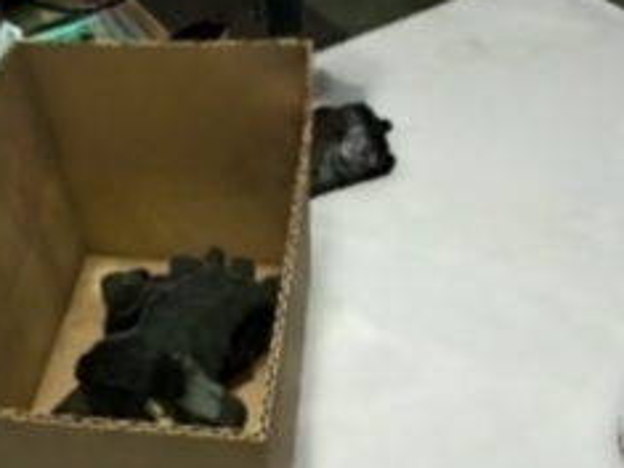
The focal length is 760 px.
<question>What depth does the camera see the spot at pixel (176, 65) at?</question>
<answer>Roughly 48.6 cm.</answer>
<question>Let me know the depth of the brown box seen at (62, 139).</question>
<answer>Roughly 53.4 cm.</answer>
<question>35 cm: is the spot at pixel (524, 227) farther than that from the camera? Answer yes or no.</question>
<answer>Yes.</answer>
<question>In this picture, how far from the camera is the spot at pixel (128, 245)?</question>
<answer>Roughly 61.1 cm.</answer>
<question>Pick the nearer of the spot at pixel (521, 198) and the spot at pixel (126, 448).</question>
<answer>The spot at pixel (126, 448).</answer>
<question>Need depth of the spot at pixel (455, 214) from the camera.</question>
<answer>Roughly 66.9 cm.</answer>
<question>depth from camera for the spot at pixel (314, 277)</question>
<answer>Roughly 61.8 cm.</answer>
